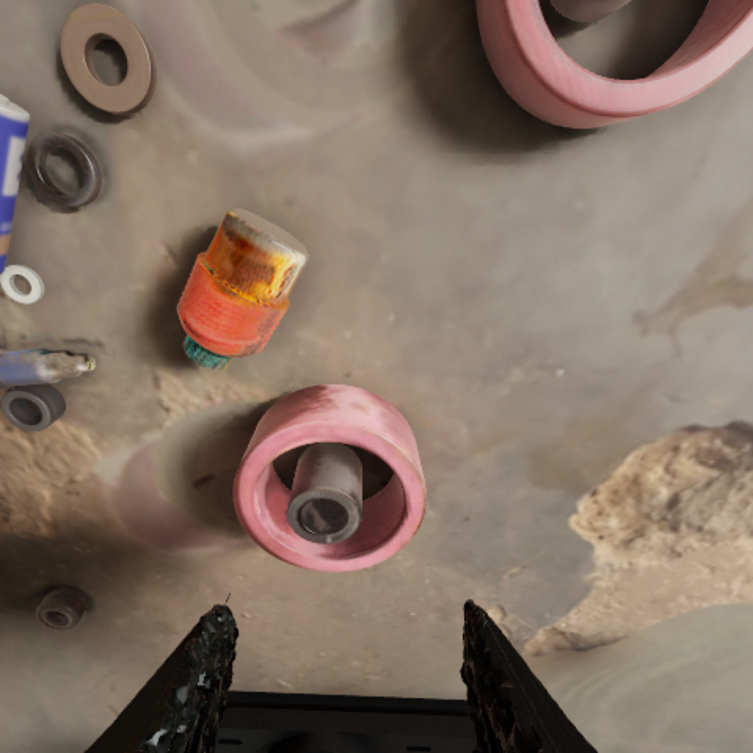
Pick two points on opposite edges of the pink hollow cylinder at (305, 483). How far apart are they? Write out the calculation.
Physical size ≈ 6.7 cm
Edge pixels: (234, 500), (418, 459)
Size in pixels = √((418 − 234)² + (500 − 459)²) = 189 px
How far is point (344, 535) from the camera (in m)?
0.148
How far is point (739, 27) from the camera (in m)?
0.093
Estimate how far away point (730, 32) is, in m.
0.093
